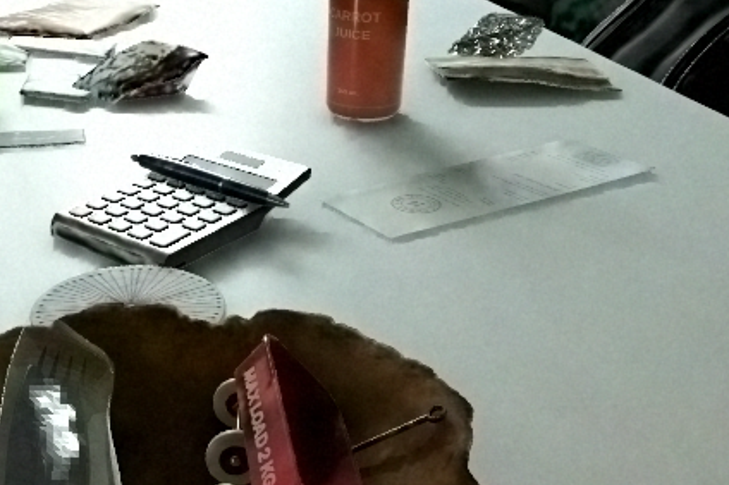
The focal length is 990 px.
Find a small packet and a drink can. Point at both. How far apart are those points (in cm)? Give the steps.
Small packet: at (119, 74), depth ≈ 88.6 cm
Drink can: at (379, 47), depth ≈ 80.7 cm
Difference across the image ≈ 22.3 cm
Depth difference = 88.6 - 80.7 = 7.9 cm
Total distance = sqrt(difference across the image^2 + depth difference^2) = sqrt(22.3^2 + 7.9^2) = 23.7 cm
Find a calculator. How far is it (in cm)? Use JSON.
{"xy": [198, 215], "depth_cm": 61.3}
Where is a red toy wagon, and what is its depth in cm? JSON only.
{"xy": [279, 454], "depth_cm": 31.0}
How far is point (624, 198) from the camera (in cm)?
69.2
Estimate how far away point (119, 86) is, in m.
0.876
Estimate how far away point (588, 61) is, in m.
1.031
